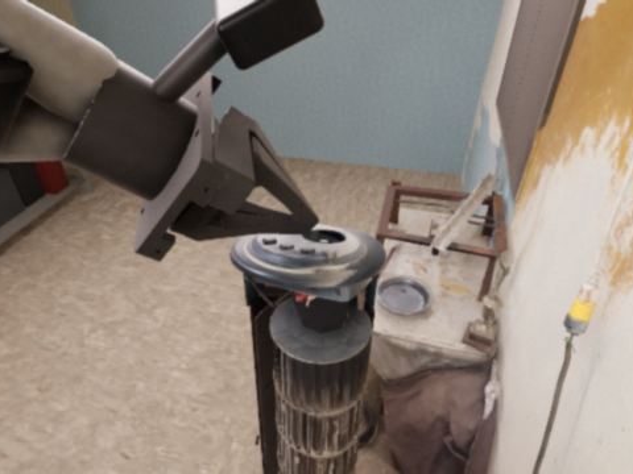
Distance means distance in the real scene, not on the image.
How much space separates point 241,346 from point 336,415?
154.4 centimetres

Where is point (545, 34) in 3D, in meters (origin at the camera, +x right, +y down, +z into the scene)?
(0.665, -0.591, 1.354)

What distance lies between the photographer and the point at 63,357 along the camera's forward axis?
5.869ft

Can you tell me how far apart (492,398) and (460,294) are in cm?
33.3

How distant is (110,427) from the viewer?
1547 mm

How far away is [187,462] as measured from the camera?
4.774ft

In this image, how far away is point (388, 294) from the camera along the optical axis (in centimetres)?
141.4

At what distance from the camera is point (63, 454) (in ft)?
4.79

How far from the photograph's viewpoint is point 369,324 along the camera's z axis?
1.227 ft

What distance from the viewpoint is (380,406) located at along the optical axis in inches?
62.54

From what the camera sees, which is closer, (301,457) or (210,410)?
(301,457)

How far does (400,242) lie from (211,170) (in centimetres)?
148.7

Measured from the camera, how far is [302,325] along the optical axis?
0.37 m

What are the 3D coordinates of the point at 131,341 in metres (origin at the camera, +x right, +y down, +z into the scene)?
(-0.798, 0.452, 1.865)

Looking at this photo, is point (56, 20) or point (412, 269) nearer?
point (56, 20)

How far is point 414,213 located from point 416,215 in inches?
0.40

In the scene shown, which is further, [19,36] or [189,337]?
[189,337]
